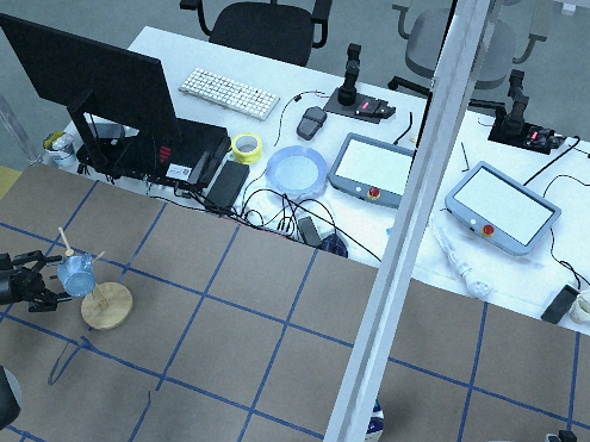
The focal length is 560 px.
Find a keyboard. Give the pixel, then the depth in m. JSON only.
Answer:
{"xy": [200, 81], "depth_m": 2.066}

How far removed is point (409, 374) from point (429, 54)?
1.66 meters

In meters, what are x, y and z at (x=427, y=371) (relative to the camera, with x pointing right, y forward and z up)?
(0.333, 1.402, -0.378)

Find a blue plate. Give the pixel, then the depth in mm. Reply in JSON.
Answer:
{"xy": [296, 166], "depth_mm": 1861}

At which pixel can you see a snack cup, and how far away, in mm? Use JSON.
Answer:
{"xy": [56, 151], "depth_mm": 1802}

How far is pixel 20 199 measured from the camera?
170.8 cm

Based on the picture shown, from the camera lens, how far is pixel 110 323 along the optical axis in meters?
1.47

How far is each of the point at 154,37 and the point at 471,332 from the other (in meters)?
1.64

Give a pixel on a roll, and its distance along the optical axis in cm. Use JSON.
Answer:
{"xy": [243, 138], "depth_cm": 189.2}

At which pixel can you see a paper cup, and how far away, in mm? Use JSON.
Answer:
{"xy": [588, 304], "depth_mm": 1548}

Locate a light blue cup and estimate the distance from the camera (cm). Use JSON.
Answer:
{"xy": [72, 280], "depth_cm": 121.4}

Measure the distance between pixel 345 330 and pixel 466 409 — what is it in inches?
13.77

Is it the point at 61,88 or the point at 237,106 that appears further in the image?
the point at 237,106

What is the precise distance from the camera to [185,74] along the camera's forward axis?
6.932ft

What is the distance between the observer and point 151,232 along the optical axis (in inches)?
64.41

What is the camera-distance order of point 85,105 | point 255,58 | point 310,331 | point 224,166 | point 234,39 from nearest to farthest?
point 310,331 < point 85,105 < point 224,166 < point 255,58 < point 234,39

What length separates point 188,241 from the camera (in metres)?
1.62

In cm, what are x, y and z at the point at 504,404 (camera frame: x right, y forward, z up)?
(51.0, 135.4, -44.6)

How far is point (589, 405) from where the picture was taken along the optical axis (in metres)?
1.35

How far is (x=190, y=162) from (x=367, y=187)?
0.58 metres

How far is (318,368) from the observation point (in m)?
1.41

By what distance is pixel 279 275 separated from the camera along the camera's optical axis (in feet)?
5.10

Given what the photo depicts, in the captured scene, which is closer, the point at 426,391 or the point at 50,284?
the point at 426,391
